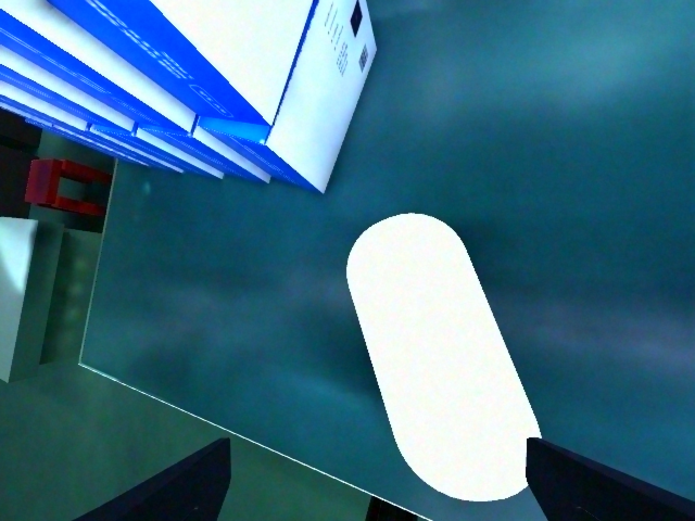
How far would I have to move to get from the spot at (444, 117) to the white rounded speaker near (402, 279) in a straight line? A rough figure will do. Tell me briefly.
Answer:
Roughly 0.19 m in a straight line.
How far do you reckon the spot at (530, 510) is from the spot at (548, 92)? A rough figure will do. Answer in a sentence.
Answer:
That's roughly 0.36 m.
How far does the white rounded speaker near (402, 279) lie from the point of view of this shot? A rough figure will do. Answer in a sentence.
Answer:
I'd say 0.15 m.
